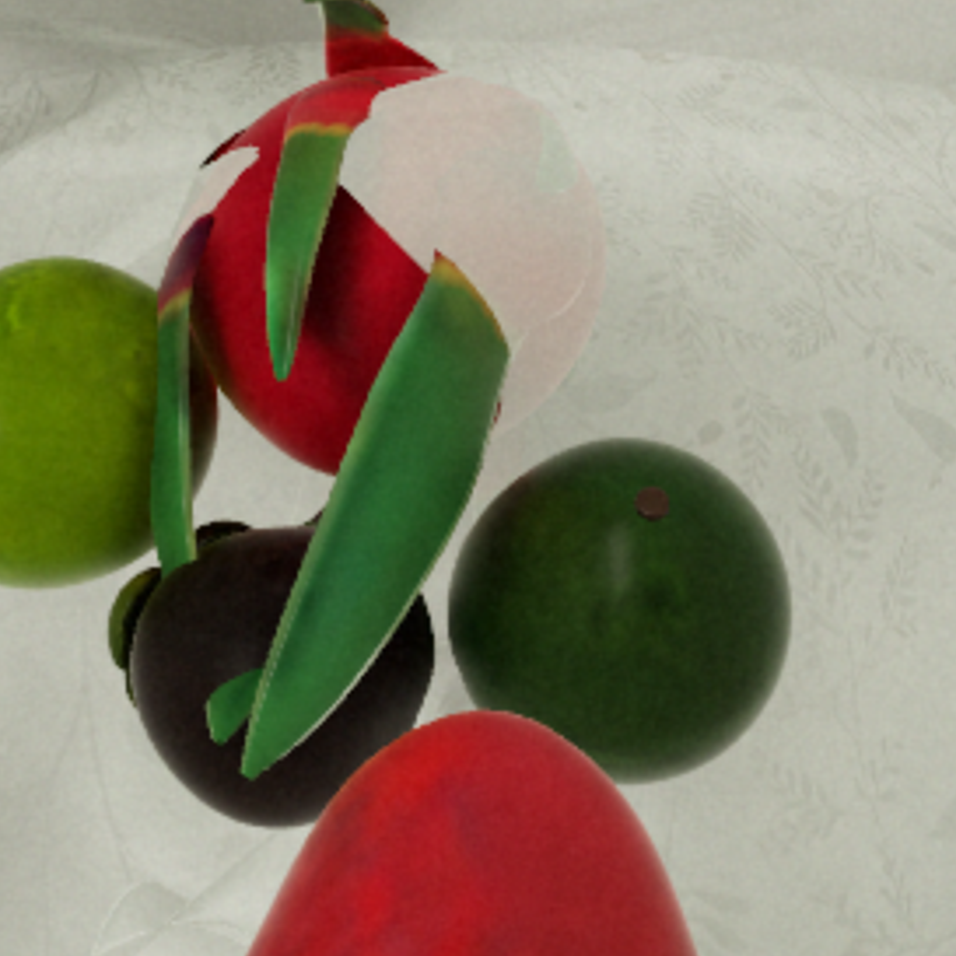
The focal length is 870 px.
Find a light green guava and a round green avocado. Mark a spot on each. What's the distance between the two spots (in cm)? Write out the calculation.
Light green guava: at (57, 502), depth ≈ 15.7 cm
Round green avocado: at (674, 660), depth ≈ 14.5 cm
Offset in the image plane ≈ 11.9 cm
Depth offset = 15.7 - 14.5 = 1.2 cm
Straight-line distance = √(offset in the image plane² + depth offset²) = √(11.9² + 1.2²) = 12.0 cm
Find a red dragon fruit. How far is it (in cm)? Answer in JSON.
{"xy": [274, 246], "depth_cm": 14.2}
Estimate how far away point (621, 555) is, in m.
0.143
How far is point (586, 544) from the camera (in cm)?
14.5
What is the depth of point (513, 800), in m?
0.067
